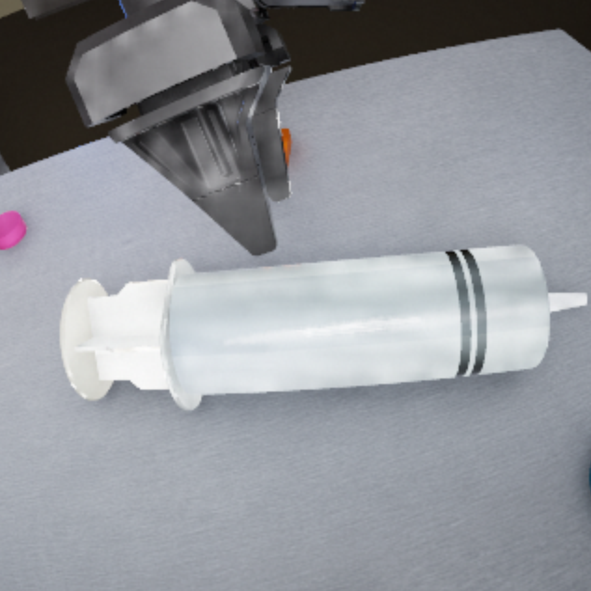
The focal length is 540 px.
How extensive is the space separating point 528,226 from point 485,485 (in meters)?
0.187

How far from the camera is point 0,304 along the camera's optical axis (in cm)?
38.2

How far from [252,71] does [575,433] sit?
249 millimetres

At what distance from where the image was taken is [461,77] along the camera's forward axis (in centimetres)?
47.6

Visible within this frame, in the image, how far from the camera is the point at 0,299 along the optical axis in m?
0.386

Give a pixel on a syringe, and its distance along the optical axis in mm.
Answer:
(209,345), 263 mm

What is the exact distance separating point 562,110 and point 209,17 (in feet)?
1.313

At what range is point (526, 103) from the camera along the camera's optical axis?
0.441 meters

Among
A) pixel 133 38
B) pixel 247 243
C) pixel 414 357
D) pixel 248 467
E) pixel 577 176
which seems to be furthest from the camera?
pixel 577 176

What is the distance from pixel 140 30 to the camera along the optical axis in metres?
0.145

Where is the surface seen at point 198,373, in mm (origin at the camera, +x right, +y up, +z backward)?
(-49, -40, -270)

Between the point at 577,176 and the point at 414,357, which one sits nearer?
the point at 414,357

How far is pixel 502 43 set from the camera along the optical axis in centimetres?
50.7

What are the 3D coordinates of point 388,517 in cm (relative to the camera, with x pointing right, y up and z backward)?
(4.9, -11.3, -26.0)

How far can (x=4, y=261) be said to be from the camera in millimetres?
411

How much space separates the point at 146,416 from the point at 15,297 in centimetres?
16.4

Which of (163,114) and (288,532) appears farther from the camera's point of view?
(288,532)

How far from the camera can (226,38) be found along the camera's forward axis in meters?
0.145
